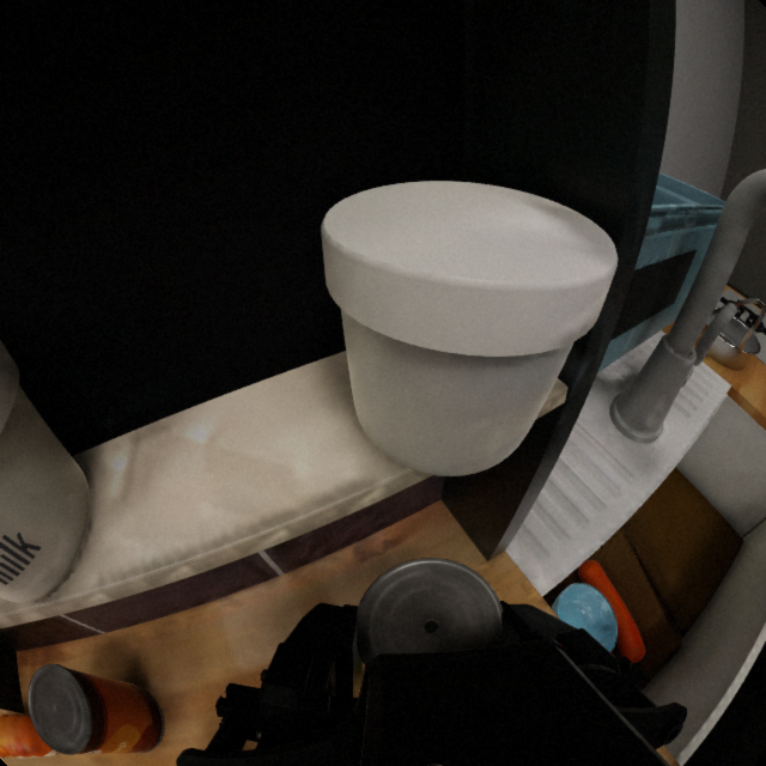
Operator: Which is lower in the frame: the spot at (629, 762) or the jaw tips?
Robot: The spot at (629, 762).
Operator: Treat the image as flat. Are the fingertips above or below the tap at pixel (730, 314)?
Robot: Below.
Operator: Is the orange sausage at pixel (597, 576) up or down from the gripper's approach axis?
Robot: Down.
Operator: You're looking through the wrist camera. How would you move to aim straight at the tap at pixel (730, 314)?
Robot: 23.6 centimetres to the right, 14.1 centimetres up.
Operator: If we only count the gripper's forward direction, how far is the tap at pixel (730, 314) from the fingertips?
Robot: 6.2 centimetres.
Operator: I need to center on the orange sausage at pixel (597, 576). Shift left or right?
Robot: Right.
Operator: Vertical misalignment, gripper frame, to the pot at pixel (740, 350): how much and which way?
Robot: 13.7 centimetres up.
